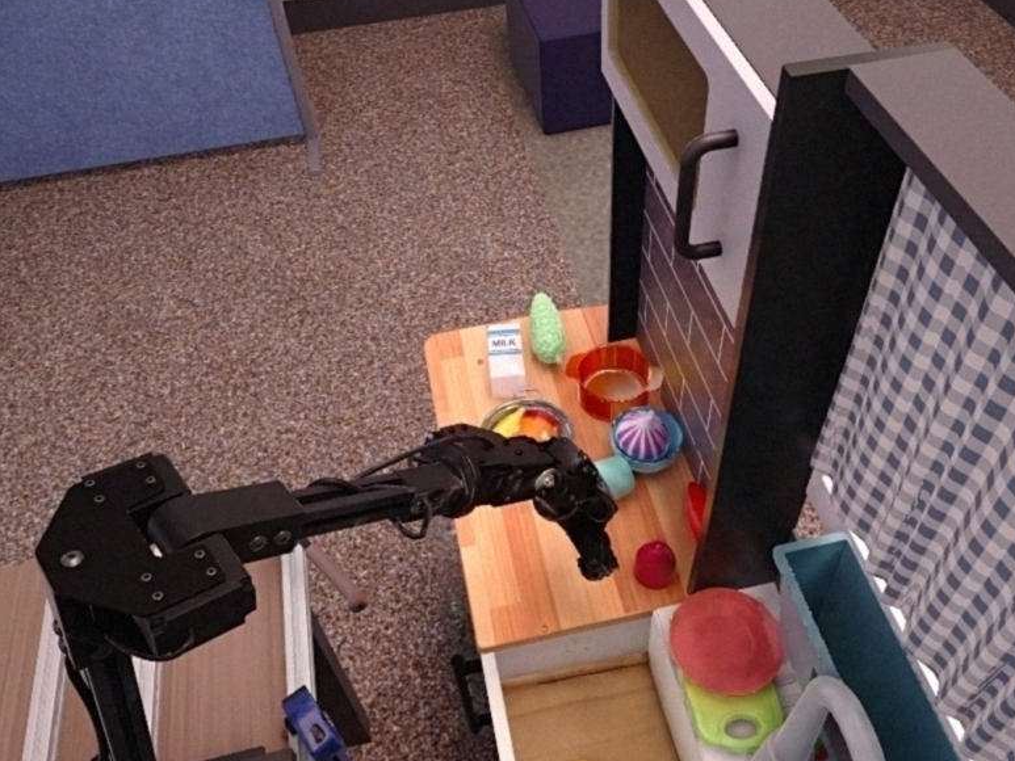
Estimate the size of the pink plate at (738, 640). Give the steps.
Actual size ≈ 9.7 cm
Edges: (684, 599), (768, 683)
Apparent size = sqrt((768 - 684)^2 + (683 - 599)^2) = 119 px
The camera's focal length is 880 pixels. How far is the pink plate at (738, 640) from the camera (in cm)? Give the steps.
Distance = focal length * actual size / apparent size = 880 * 9.7 / 119 = 71.7 cm
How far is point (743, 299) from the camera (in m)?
0.52
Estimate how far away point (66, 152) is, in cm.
210.2
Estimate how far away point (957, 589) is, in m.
0.47
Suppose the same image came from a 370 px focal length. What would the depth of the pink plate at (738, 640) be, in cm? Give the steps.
Distance = focal length * actual size / apparent size = 370 * 9.7 / 119 = 30.2 cm
